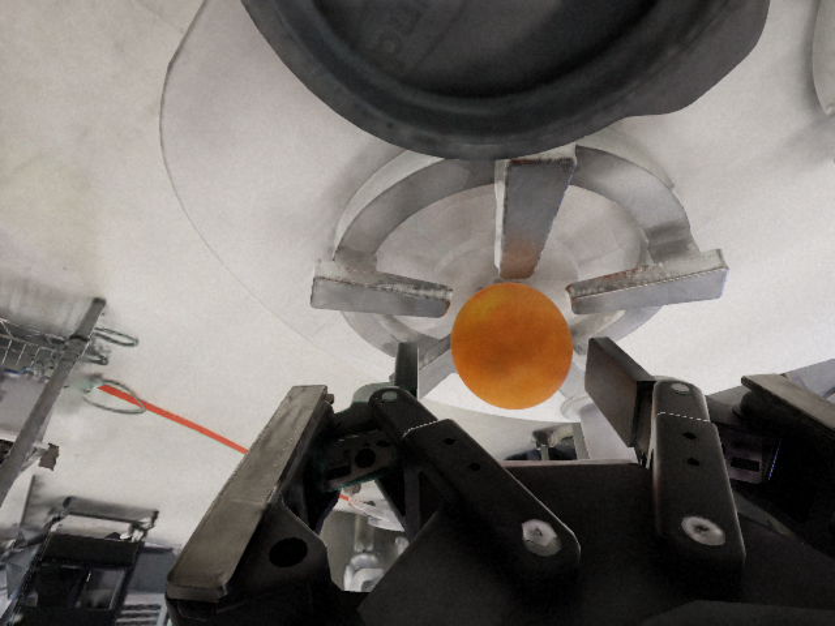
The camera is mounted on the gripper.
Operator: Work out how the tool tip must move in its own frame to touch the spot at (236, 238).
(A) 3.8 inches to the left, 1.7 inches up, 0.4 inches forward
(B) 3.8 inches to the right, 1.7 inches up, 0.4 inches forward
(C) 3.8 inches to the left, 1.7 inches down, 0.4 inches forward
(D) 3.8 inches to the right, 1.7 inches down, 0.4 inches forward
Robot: (A) 3.8 inches to the left, 1.7 inches up, 0.4 inches forward
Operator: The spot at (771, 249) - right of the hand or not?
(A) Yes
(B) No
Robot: (A) Yes
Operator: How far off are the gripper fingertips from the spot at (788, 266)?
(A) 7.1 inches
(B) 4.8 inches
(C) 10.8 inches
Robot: (B) 4.8 inches
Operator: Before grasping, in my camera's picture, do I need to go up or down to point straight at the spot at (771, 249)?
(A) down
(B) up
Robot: (B) up
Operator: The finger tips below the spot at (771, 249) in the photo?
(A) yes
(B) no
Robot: (A) yes
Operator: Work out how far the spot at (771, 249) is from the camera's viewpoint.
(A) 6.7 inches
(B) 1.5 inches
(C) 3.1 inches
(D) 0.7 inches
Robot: (A) 6.7 inches
